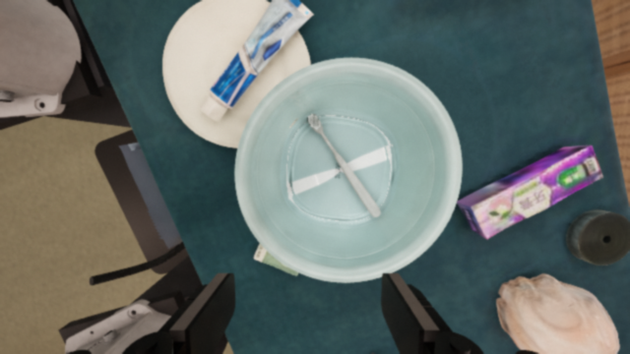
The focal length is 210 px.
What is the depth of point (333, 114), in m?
0.32
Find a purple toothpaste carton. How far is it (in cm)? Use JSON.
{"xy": [524, 203], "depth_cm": 30.1}
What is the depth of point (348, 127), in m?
0.32
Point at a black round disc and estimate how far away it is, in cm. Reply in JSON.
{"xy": [599, 232], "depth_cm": 32.9}
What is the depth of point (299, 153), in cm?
32.4
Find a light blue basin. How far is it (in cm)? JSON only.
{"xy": [322, 235], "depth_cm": 31.3}
